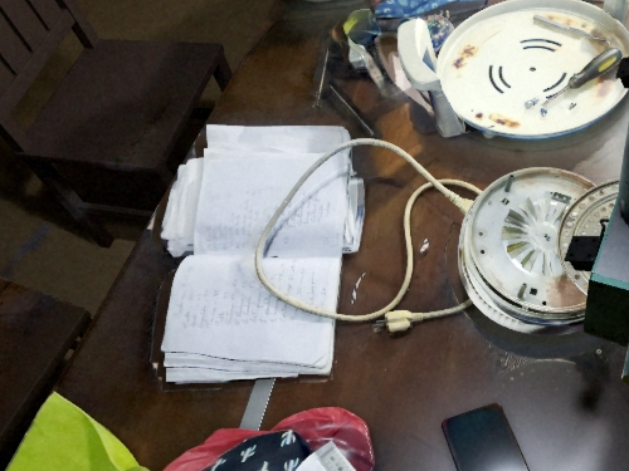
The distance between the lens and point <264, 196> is 104.4 centimeters.
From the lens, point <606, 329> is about 55.7 centimeters away.
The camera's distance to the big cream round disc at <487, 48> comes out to 111.5 centimeters.
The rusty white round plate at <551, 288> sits 79.8 centimeters from the camera.
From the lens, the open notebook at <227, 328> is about 95.2 centimeters away.
